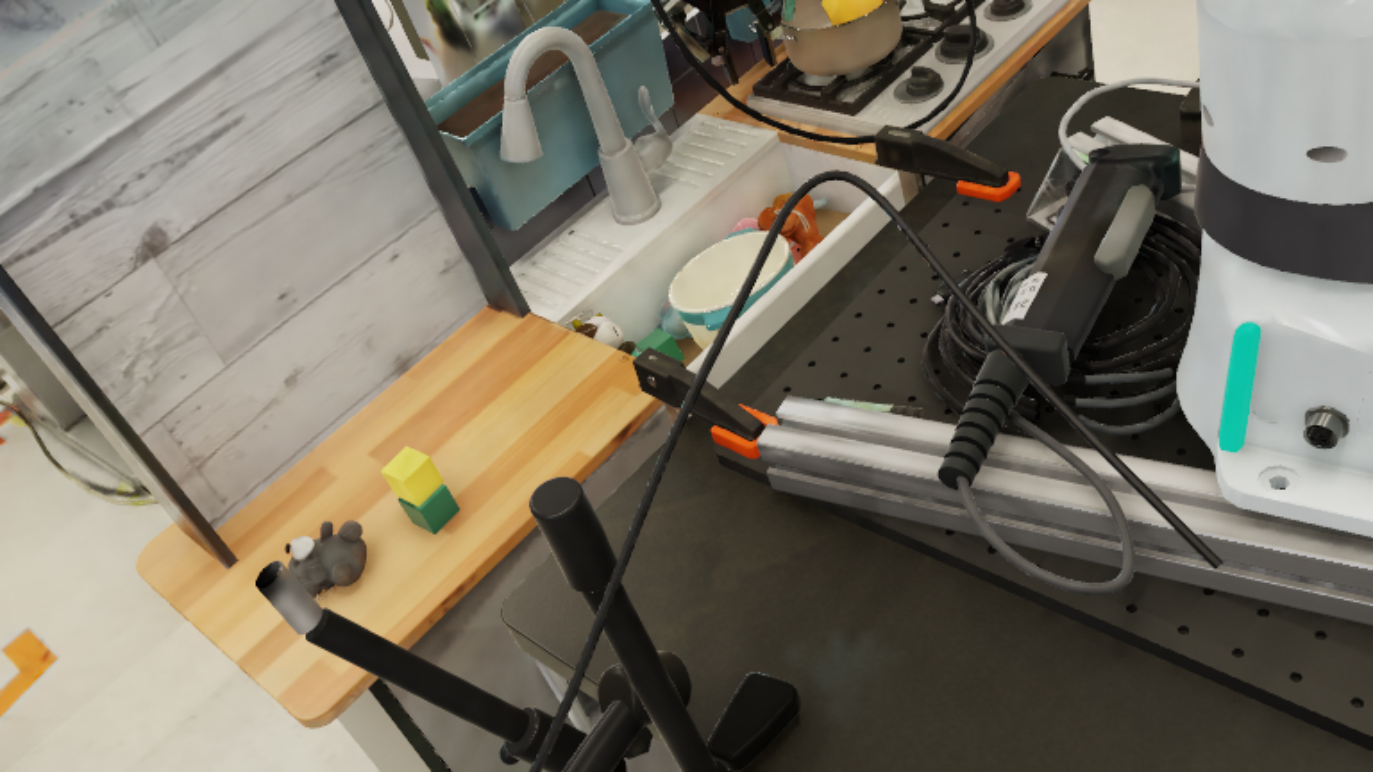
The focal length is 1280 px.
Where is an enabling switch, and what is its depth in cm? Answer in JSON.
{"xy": [1089, 215], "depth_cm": 70.8}
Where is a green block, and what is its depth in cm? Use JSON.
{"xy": [429, 520], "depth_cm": 99.0}
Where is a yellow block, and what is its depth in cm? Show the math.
Pixel: (422, 478)
Edges: (394, 457), (431, 494)
Span in the image = √((431 − 394)² + (494 − 457)²) = 52 px
True span ≈ 4.1 cm
Depth = focal length × true span ÷ span in the image = 1280 × 4.1 ÷ 52 = 100.9 cm
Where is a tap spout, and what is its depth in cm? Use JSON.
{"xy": [522, 124], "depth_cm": 112.1}
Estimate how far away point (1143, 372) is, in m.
0.671
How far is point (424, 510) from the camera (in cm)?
98.3
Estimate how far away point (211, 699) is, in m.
1.760
